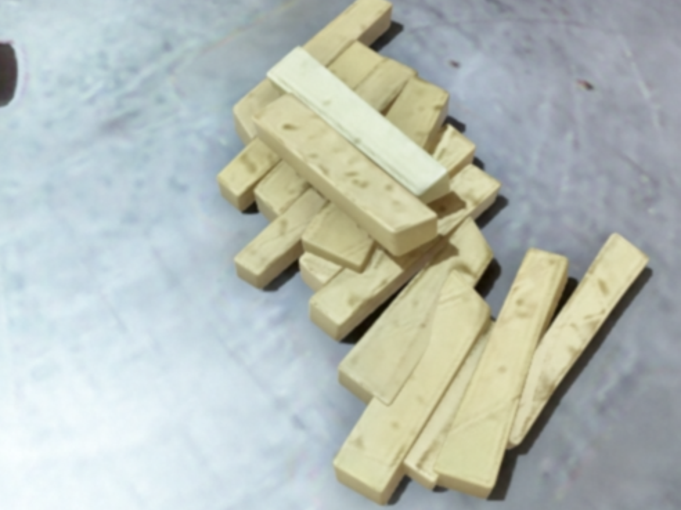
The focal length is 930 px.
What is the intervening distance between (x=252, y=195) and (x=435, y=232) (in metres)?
0.055

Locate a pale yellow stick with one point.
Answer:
(379, 427)

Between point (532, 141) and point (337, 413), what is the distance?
101 mm

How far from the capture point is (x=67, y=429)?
22.6 centimetres

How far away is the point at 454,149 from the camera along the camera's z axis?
25.7cm

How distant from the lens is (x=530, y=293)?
235mm

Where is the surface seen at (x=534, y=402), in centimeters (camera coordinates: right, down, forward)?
(4.6, 3.5, 22.3)

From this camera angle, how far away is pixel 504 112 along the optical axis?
0.905 feet

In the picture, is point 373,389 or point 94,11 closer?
point 373,389

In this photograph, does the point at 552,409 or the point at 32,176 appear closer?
the point at 552,409

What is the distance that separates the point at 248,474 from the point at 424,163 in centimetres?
8.8

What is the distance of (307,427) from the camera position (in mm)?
227

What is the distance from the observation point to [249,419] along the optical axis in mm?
228

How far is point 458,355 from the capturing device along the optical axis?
0.742ft

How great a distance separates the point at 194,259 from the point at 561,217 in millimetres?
101

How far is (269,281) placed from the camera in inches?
9.65

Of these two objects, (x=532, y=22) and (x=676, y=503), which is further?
(x=532, y=22)

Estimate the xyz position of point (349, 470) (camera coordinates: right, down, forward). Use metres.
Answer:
(0.002, 0.049, 0.213)
